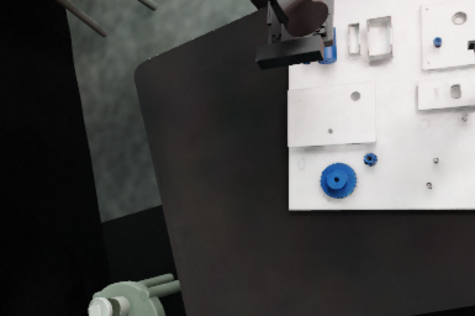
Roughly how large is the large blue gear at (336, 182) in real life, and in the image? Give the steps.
Real size ≈ 6.1 cm
Edge pixels: (325, 193), (351, 168)
Size in the image = sqrt((351 - 325)^2 + (193 - 168)^2) = 36 px
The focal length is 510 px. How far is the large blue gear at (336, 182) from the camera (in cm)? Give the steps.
Depth = focal length * real size / size in the image = 510 * 6.1 / 36 = 86.4 cm
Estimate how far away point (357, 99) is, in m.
0.880
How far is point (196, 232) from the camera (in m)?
1.014
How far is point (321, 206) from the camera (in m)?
0.892
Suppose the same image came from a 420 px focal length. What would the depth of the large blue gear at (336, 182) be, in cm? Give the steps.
Depth = focal length * real size / size in the image = 420 * 6.1 / 36 = 71.2 cm
